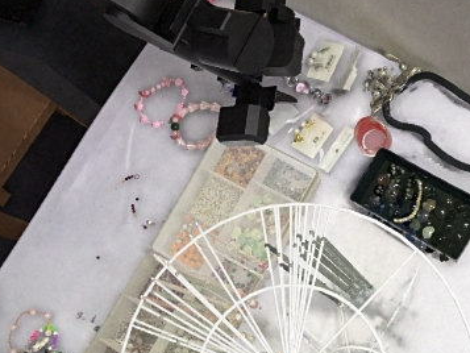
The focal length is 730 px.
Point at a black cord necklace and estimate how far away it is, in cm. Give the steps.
Pixel: (383, 99)
Endpoints: (427, 147), (463, 90)
Apparent span = √((463 − 427)² + (147 − 90)²) = 67 px
Real span ≈ 7.9 cm
Distance from the camera = focal length × real span / apparent span = 730 × 7.9 / 67 = 86.1 cm
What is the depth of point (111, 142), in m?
0.949
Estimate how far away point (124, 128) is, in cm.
95.0
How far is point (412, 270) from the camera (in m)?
0.829
